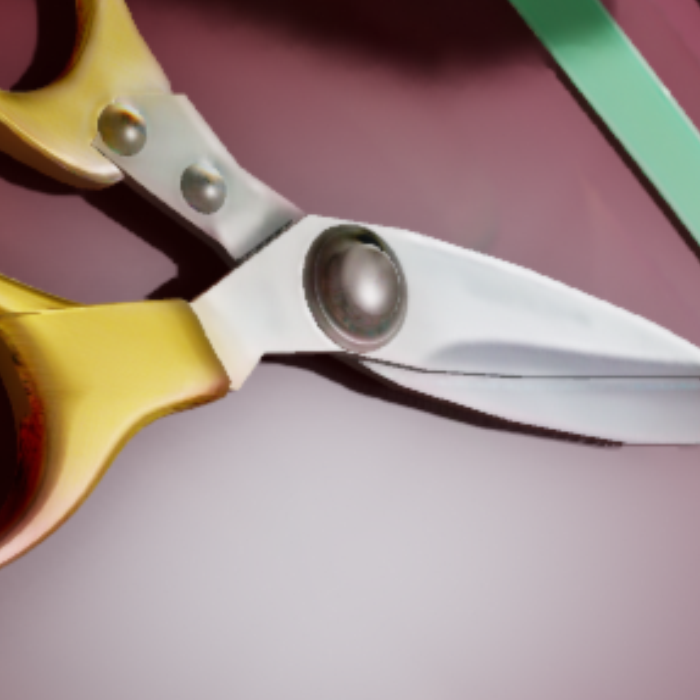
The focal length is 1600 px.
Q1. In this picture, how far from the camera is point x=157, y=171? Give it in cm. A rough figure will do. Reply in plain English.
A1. Point x=157, y=171 lies at roughly 19 cm from the camera.

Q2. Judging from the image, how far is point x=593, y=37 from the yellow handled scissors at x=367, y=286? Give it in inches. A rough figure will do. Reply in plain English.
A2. The 3D distance between point x=593, y=37 and the yellow handled scissors at x=367, y=286 comes to 3 in.

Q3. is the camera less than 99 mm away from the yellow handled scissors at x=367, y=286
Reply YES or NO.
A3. NO

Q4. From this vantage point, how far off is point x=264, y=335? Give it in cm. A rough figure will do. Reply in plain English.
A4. The range from the camera to point x=264, y=335 is 19 cm.

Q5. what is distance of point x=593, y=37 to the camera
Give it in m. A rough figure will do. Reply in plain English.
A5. The range from the camera to point x=593, y=37 is 0.24 m.

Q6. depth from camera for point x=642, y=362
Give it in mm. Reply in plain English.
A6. The distance between the lens and point x=642, y=362 is 229 mm.

